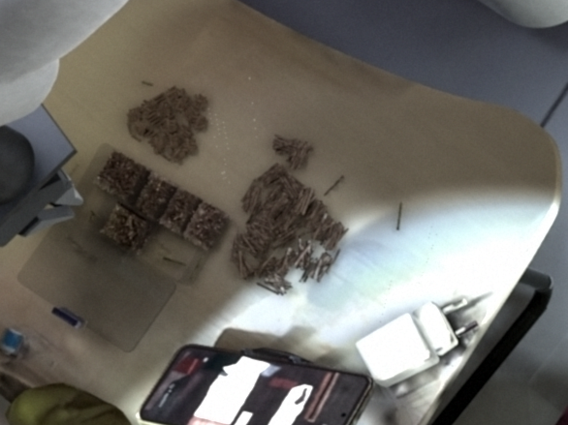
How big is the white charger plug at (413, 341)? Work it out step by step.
Actual size ≈ 6.2 cm
Opposite edges: (367, 367), (448, 323)
Apparent size = √((448 − 367)² + (367 − 323)²) = 92 px
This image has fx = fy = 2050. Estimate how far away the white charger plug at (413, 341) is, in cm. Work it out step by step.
Distance = focal length × actual size ÷ apparent size = 2050 × 6.2 ÷ 92 = 138.2 cm
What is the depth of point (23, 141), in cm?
143.8
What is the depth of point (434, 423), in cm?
161.2
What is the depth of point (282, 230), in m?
1.469
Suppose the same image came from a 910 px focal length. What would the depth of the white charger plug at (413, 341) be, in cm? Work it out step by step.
Distance = focal length × actual size ÷ apparent size = 910 × 6.2 ÷ 92 = 61.3 cm
